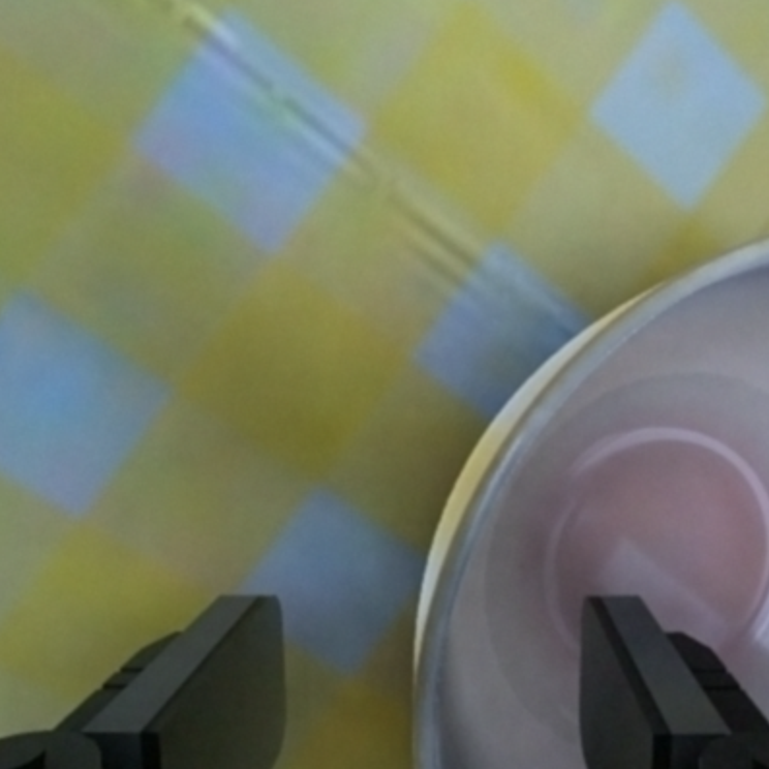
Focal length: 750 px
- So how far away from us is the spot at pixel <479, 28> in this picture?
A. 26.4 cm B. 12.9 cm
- B
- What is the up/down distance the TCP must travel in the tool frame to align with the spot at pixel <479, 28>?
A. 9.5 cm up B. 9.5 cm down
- A
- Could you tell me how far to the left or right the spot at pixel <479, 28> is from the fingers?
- 0.6 cm to the right
